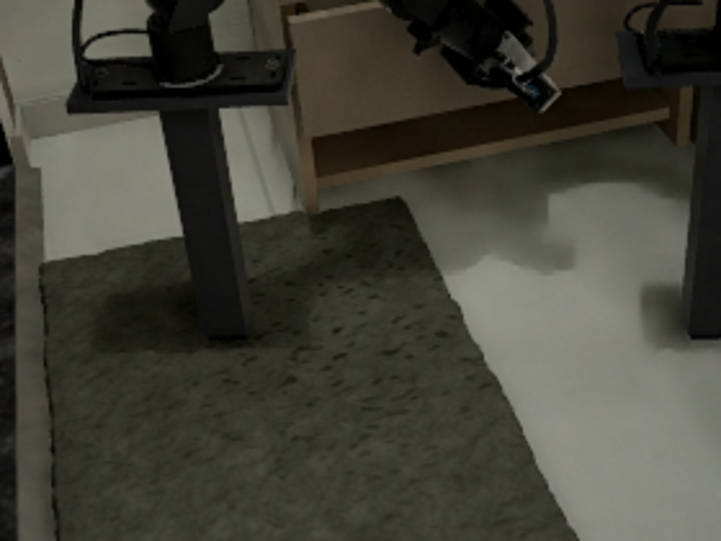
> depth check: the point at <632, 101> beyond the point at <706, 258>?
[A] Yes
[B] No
A
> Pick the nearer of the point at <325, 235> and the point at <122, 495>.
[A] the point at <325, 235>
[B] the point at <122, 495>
B
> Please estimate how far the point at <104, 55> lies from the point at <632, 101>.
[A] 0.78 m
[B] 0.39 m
A
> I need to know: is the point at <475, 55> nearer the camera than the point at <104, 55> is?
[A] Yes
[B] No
A
